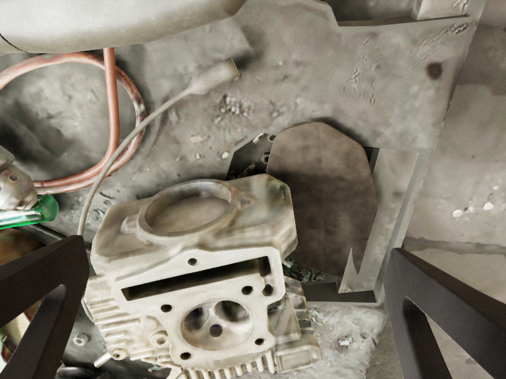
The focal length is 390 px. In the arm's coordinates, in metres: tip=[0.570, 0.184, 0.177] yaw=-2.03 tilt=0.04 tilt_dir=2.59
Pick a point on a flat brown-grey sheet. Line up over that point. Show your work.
Flat brown-grey sheet: pixel (327, 239)
Going straight down, the gripper lands at: (249, 85)
Gap right in the image ≈ 0.073 m
Gap up in the image ≈ -0.134 m
Image right, in the arm's axes = (cos(yaw), sin(yaw)) = (cos(-2.03), sin(-2.03)) = (-0.443, -0.896)
Image up, in the arm's axes = (-sin(yaw), cos(yaw)) = (0.896, -0.443)
Move = gap right · image right + gap up · image up = 0.073 · (-0.443, -0.896) + (-0.134) · (0.896, -0.443) = (-0.152, -0.006) m
Goal = tip + move = (0.570, 0.184) + (-0.152, -0.006) = (0.418, 0.178) m
Distance to move = √((-0.152)² + (-0.006)²) = 0.152 m
Already lined up (within 0.02 m)? 0.152 ≥ 0.02, so no
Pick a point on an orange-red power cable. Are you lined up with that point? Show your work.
Orange-red power cable: pixel (114, 137)
Going straight down, the gripper lands at: (249, 85)
Gap right in the image ≈ -0.088 m
Gap up in the image ≈ -0.034 m
Image right, in the arm's axes = (cos(yaw), sin(yaw)) = (cos(-2.03), sin(-2.03)) = (-0.443, -0.896)
Image up, in the arm's axes = (-sin(yaw), cos(yaw)) = (0.896, -0.443)
Move = gap right · image right + gap up · image up = -0.088 · (-0.443, -0.896) + (-0.034) · (0.896, -0.443) = (0.009, 0.094) m
Goal = tip + move = (0.570, 0.184) + (0.009, 0.094) = (0.579, 0.278) m
Distance to move = √(0.009² + 0.094²) = 0.094 m
Lined up (within 0.02 m)? 0.094 ≥ 0.02, so no
